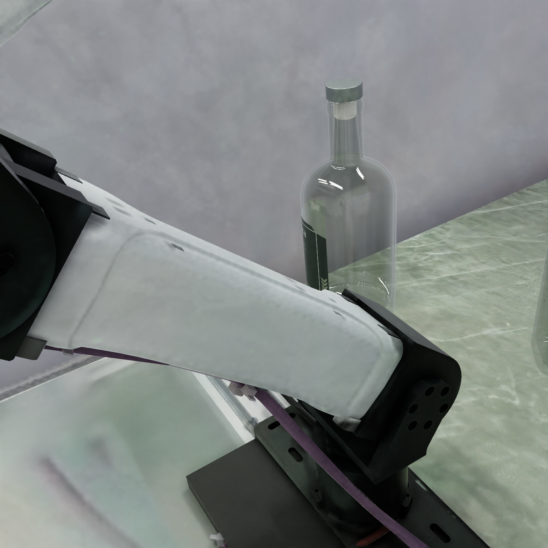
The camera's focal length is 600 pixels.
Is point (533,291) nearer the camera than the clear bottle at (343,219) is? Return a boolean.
false
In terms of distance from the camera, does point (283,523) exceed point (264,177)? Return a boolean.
false
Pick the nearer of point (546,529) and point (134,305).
Closer: point (134,305)
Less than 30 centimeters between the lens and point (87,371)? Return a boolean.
false
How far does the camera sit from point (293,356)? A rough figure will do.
The camera is 30 centimeters from point (293,356).
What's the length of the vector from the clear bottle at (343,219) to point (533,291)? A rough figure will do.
Close to 24 centimeters.
